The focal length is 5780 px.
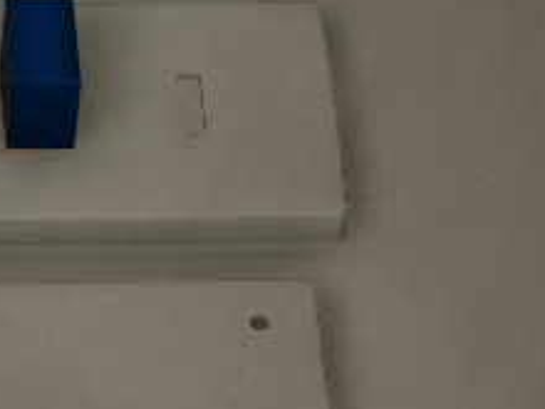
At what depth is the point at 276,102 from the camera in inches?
40.67

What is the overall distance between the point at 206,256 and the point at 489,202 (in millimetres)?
53

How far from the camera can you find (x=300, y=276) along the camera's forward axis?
3.343ft

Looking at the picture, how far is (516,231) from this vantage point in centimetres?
103.0

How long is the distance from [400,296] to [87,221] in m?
0.057

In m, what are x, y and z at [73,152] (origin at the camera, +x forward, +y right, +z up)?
(1.021, -0.035, 0.009)

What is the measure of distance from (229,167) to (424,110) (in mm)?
44

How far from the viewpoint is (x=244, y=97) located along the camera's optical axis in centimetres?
103.3

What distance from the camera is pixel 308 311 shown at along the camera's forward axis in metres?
1.002

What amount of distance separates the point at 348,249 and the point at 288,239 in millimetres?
11

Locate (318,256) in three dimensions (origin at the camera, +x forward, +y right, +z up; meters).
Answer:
(1.022, 0.008, -0.009)

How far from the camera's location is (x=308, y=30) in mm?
1045

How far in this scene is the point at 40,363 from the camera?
99.0cm

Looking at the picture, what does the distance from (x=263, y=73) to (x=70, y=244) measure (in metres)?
0.050

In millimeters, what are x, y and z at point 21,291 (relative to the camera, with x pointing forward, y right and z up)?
(999, -43, -15)

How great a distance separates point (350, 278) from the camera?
3.345ft

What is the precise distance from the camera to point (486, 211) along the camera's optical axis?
1.032 meters

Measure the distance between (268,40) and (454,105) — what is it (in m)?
0.036
